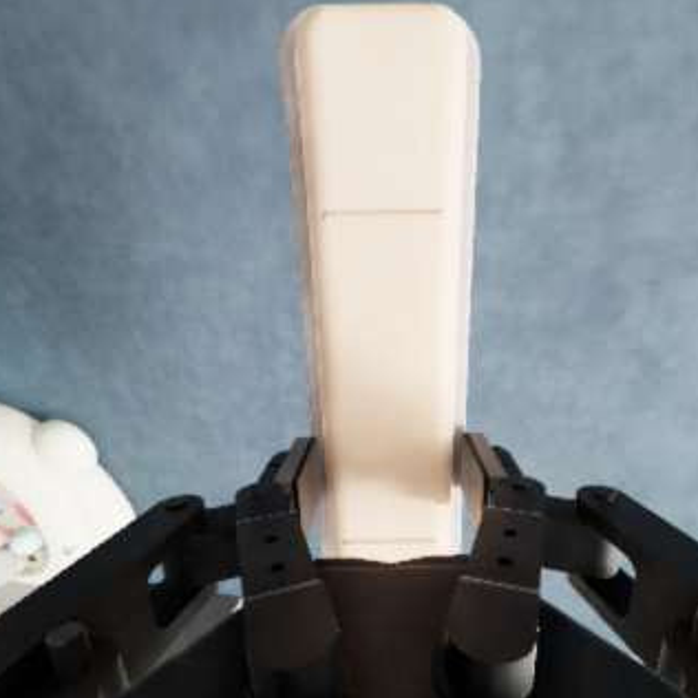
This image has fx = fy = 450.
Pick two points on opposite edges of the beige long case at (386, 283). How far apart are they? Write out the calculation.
Actual size ≈ 5.2 cm
Opposite edges: (300, 283), (469, 283)
Apparent size = 469 − 300 = 169 px
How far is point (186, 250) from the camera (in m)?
0.289
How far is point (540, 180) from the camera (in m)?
0.228
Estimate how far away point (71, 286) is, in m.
0.322
